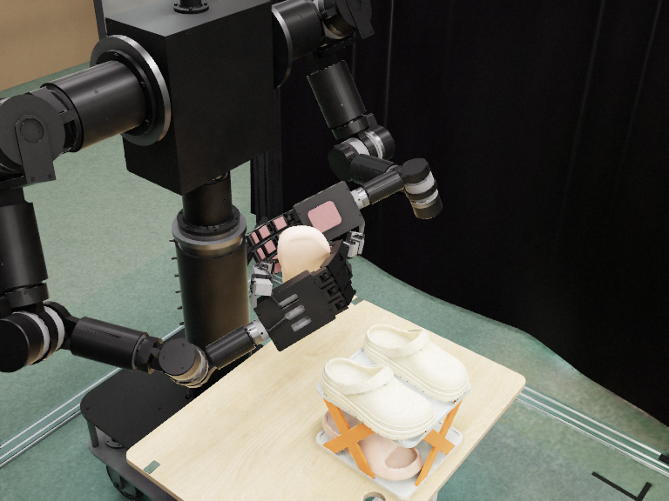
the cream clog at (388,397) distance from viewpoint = 1.60 m
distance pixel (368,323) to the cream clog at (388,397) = 0.58 m
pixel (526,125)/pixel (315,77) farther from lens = Pixel (526,125)
